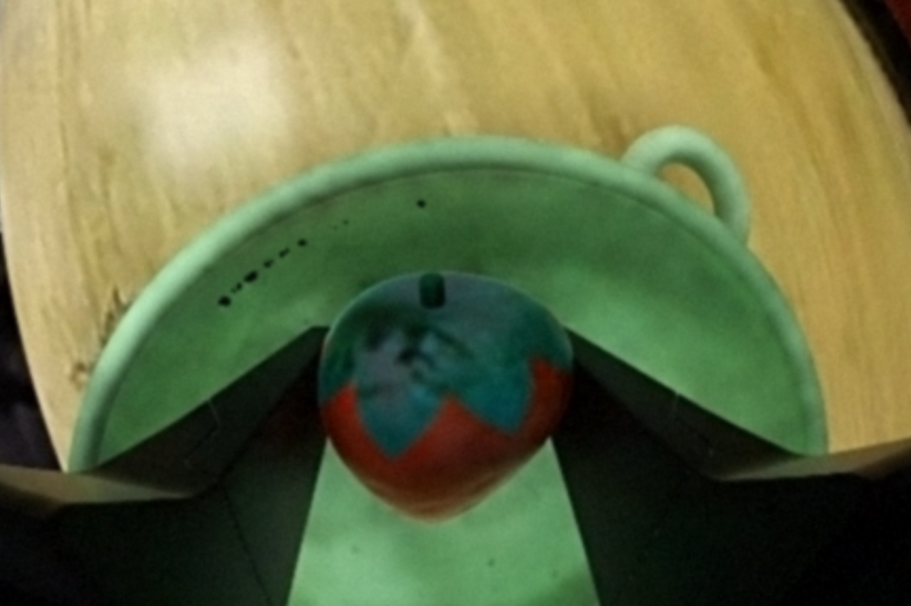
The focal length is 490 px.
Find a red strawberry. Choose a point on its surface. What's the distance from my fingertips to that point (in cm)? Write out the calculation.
Where the fingertips would meet: at (428, 350), depth ≈ 9.8 cm
Red strawberry: at (456, 426), depth ≈ 6.4 cm
Ahead = object depth - fingertip depth = 6.4 - 9.8 = -3.4 cm
Right of the fingertips ≈ 0.3 cm
Down from the fingertips ≈ 0.5 cm
Total distance = √(ahead² + right² + down²) = √((-3.4)² + 0.3² + 0.5²) = 3.4 cm
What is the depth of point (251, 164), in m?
0.13
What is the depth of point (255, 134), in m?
0.13
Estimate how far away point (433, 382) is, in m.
0.07
